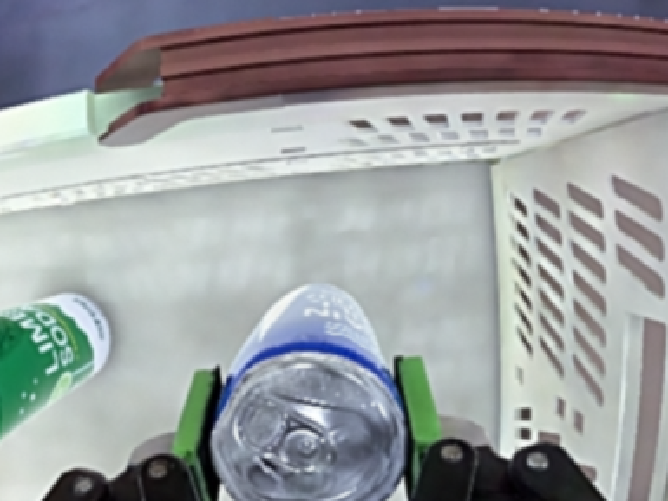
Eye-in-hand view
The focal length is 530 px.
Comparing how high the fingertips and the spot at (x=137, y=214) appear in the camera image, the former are lower.
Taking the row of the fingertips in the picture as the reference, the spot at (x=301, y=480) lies below it.
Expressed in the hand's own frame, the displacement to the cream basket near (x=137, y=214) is 99 millimetres left, 3 millimetres up and 149 millimetres forward.
